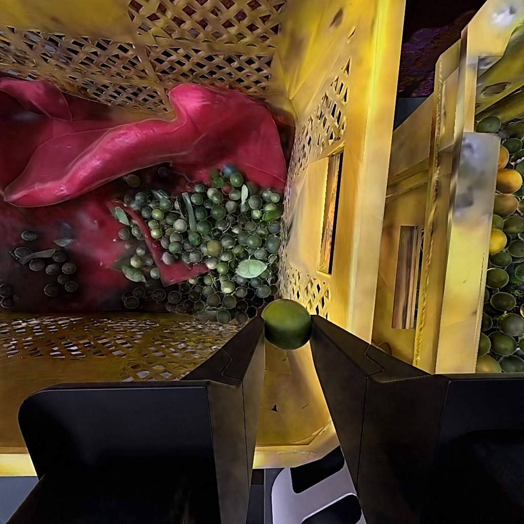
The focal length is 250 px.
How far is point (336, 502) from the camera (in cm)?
49.5
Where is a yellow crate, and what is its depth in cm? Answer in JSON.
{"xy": [311, 29], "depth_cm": 21.5}
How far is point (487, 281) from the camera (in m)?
0.243
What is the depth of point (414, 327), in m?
0.250
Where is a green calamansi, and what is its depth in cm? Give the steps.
Position in the image: (290, 332)
Edge pixels: (282, 298), (291, 349)
Size in pixels = sqrt((291 - 282)^2 + (349 - 298)^2) = 52 px
Physical size ≈ 2.1 cm
Depth = focal length * physical size / size in pixels = 250 * 2.1 / 52 = 10.1 cm
